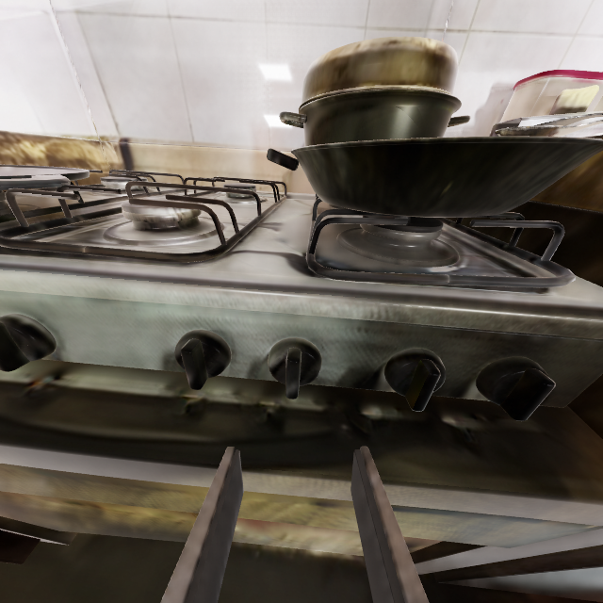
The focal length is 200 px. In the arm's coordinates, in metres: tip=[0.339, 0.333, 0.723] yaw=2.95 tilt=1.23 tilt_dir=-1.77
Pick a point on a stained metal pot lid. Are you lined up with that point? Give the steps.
Stained metal pot lid: at (350, 66)
Going straight down, the gripper lands at: (287, 571)
Offset right in the picture: about 0.052 m
Offset up in the picture: about 0.335 m
Picture right, in the arm's axes = (cos(yaw), sin(yaw)) = (cos(2.95), sin(2.95)) = (-0.982, 0.190)
Picture up, in the arm's axes = (-sin(yaw), cos(yaw)) = (-0.190, -0.982)
Move = offset right * picture right + offset up * picture up = 0.052 * (-0.982, 0.190) + 0.335 * (-0.190, -0.982) = (-0.115, -0.319) m
Target = tip + move = (0.339, 0.333) + (-0.115, -0.319) = (0.224, 0.014) m
Distance to move = sqrt((-0.115)^2 + (-0.319)^2) = 0.339 m
Lined up (within 0.02 m)? 0.339 >= 0.02, so no
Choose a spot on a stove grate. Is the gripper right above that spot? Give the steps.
Stove grate: at (378, 277)
Going straight down, the gripper lands at: (287, 571)
Offset right in the picture: about 0.051 m
Offset up in the picture: about 0.085 m
Picture right, in the arm's axes = (cos(yaw), sin(yaw)) = (cos(2.95), sin(2.95)) = (-0.982, 0.190)
Picture up, in the arm's axes = (-sin(yaw), cos(yaw)) = (-0.190, -0.982)
Move = offset right * picture right + offset up * picture up = 0.051 * (-0.982, 0.190) + 0.085 * (-0.190, -0.982) = (-0.066, -0.074) m
Target = tip + move = (0.339, 0.333) + (-0.066, -0.074) = (0.273, 0.259) m
Distance to move = sqrt((-0.066)^2 + (-0.074)^2) = 0.099 m
Lined up (within 0.02 m)? 0.099 >= 0.02, so no
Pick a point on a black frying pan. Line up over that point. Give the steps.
Black frying pan: at (496, 187)
Going straight down, the gripper lands at: (287, 571)
Offset right in the picture: about 0.110 m
Offset up in the picture: about 0.099 m
Picture right, in the arm's axes = (cos(yaw), sin(yaw)) = (cos(2.95), sin(2.95)) = (-0.982, 0.190)
Picture up, in the arm's axes = (-sin(yaw), cos(yaw)) = (-0.190, -0.982)
Move = offset right * picture right + offset up * picture up = 0.110 * (-0.982, 0.190) + 0.099 * (-0.190, -0.982) = (-0.127, -0.076) m
Target = tip + move = (0.339, 0.333) + (-0.127, -0.076) = (0.212, 0.257) m
Distance to move = sqrt((-0.127)^2 + (-0.076)^2) = 0.148 m
Lined up to begin with (within 0.02 m)? 0.148 >= 0.02, so no
